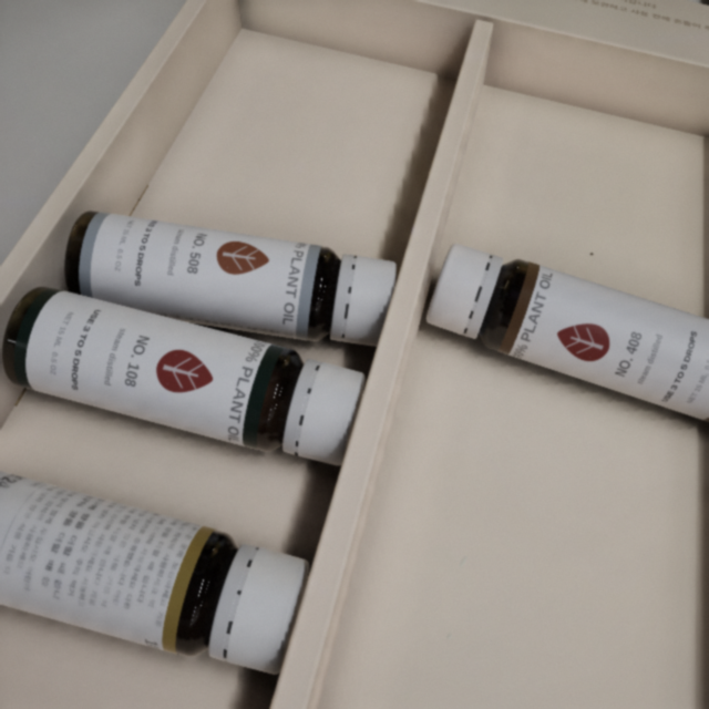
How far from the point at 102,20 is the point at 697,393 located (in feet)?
0.768

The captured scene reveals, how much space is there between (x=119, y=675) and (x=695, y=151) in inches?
9.11

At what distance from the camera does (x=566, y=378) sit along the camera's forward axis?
0.665 feet

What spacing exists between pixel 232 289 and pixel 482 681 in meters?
0.102

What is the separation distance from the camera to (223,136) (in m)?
0.243

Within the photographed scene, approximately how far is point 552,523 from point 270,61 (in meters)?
0.180

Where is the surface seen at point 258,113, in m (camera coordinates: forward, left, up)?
(0.251, 0.031, 0.077)

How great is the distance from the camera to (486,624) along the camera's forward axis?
0.541 ft

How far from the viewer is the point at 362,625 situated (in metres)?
0.162

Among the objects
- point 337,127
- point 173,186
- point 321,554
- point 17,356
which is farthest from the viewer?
point 337,127

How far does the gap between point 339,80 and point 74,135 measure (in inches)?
3.46

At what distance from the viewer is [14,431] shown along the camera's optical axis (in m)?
0.180

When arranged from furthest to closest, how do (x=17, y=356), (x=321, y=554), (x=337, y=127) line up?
(x=337, y=127) → (x=17, y=356) → (x=321, y=554)

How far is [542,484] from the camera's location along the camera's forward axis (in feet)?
0.606

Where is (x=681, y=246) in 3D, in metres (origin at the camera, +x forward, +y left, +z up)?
(0.234, -0.098, 0.032)

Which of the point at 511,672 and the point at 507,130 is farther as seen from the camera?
the point at 507,130

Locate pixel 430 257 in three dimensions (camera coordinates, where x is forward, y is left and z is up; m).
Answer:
(0.194, -0.019, 0.024)

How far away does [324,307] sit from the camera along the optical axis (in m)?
0.186

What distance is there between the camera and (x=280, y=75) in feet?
0.862

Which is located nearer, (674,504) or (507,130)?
(674,504)

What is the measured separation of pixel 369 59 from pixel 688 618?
0.661ft

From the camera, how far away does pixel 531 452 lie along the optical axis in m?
0.189
